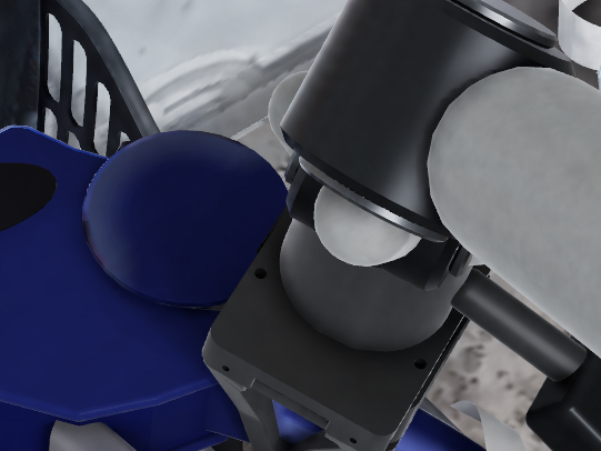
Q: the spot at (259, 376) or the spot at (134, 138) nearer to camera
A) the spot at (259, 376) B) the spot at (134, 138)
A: A
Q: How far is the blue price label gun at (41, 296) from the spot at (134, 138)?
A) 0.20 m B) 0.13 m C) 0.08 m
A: A
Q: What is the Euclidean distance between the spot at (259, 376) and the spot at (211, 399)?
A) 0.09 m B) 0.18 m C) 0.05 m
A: A
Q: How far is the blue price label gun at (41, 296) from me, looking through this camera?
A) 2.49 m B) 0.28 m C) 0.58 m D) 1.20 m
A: D
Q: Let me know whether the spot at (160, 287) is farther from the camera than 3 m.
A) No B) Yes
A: A
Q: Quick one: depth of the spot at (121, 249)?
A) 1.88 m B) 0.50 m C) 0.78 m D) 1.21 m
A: D
